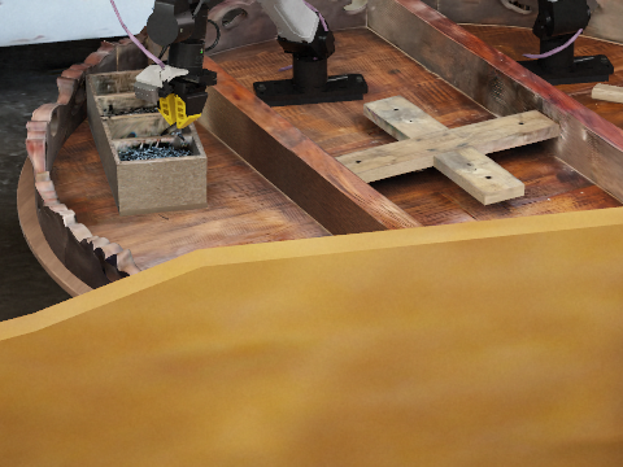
estimated depth of the wooden cross brace located at (431, 144) (m)	4.57
estimated depth of the spot at (200, 136) (m)	4.75
estimated depth of the spot at (204, 65) (m)	4.81
